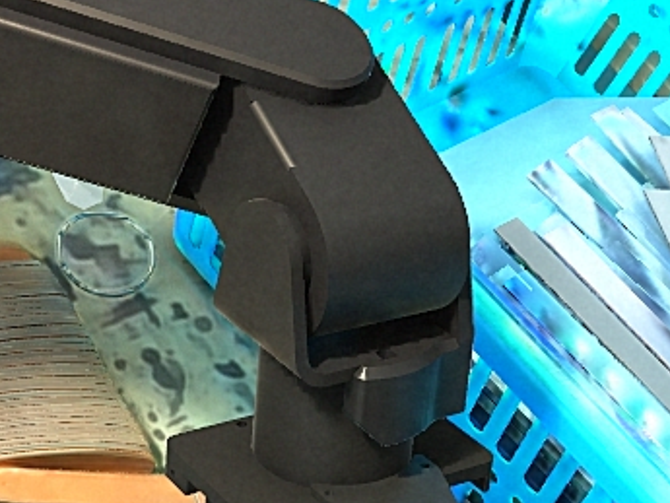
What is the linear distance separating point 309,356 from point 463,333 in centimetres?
5.6

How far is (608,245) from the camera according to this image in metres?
0.851

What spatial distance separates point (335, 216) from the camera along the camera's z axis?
56.4 centimetres

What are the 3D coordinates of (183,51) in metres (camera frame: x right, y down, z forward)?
(-0.049, -0.065, 0.576)

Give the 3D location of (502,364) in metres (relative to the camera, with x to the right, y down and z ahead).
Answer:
(0.065, 0.044, 0.694)

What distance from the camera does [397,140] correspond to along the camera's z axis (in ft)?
1.952

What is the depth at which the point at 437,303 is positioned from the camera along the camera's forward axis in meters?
0.601

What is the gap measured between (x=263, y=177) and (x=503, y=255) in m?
0.249

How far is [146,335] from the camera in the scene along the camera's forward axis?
87.1cm

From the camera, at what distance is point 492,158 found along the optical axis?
38.29 inches

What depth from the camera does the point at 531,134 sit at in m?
1.003

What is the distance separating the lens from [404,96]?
1.048 metres

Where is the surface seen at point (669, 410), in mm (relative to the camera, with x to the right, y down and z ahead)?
(147, 70, 780)

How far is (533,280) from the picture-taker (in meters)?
0.804
